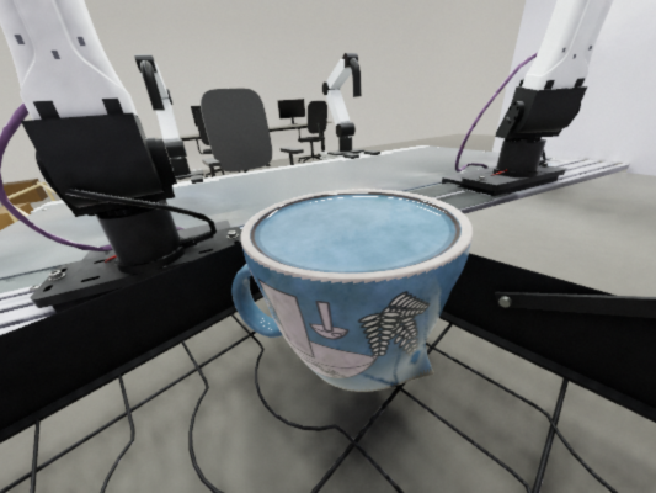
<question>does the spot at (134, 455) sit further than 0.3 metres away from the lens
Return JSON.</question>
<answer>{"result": false}</answer>
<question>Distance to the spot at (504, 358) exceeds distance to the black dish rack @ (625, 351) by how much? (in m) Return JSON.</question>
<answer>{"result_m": 0.058}</answer>
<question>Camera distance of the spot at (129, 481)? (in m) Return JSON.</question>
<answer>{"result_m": 0.123}</answer>
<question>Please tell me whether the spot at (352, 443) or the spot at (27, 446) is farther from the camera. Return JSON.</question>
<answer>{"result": "spot at (27, 446)"}</answer>
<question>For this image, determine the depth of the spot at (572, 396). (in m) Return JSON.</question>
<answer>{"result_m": 0.154}</answer>
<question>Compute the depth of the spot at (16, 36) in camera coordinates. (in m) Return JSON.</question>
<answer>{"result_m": 0.155}</answer>
